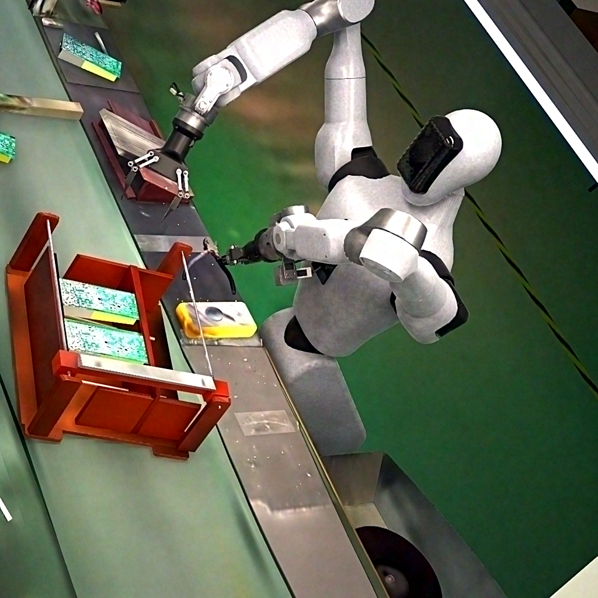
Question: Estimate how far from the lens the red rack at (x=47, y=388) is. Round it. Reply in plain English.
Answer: Measured from the camera, the red rack at (x=47, y=388) is 2.3 m away.

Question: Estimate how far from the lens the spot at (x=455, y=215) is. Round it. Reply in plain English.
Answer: The distance from the camera to the spot at (x=455, y=215) is 2.6 m.

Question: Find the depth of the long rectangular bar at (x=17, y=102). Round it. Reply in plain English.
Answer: Relative to the camera, the long rectangular bar at (x=17, y=102) sits at a depth of 2.9 m.

